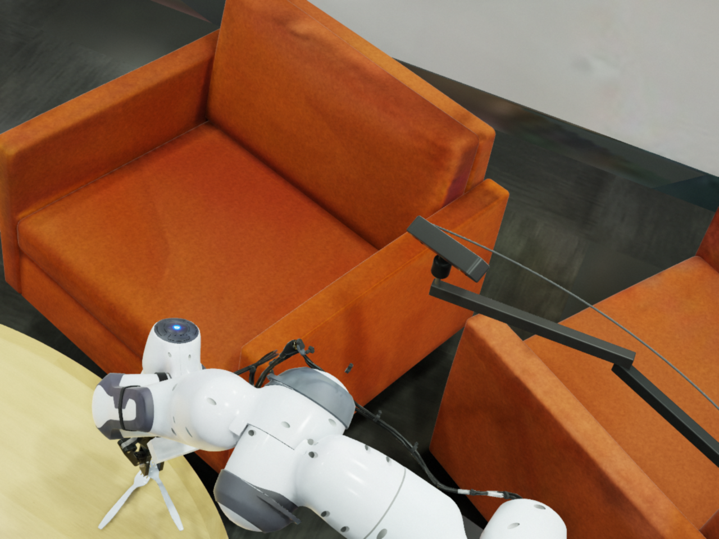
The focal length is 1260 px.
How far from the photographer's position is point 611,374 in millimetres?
2744

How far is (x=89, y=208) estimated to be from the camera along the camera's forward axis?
285.7cm

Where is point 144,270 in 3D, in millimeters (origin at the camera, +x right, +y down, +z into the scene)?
(-470, 2, 2750)

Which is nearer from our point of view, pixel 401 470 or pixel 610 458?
pixel 401 470

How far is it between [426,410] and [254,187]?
0.712 metres

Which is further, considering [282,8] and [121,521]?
[282,8]

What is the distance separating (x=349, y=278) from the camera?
2.555 meters

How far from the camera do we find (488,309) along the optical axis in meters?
1.962

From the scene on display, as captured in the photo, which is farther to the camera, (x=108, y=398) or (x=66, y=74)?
(x=66, y=74)

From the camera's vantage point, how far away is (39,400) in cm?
234.1

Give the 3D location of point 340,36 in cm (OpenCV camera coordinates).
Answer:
(-4.4, -52.6, 284.2)

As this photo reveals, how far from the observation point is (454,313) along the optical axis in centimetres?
300.0

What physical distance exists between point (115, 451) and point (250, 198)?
33.26 inches

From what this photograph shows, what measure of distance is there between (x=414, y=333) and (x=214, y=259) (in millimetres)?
484

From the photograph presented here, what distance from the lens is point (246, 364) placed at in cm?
242.1

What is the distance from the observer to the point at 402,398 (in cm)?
317.2

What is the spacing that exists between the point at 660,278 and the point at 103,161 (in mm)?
1338

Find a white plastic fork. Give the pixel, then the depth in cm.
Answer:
[171, 507], 214.3 cm
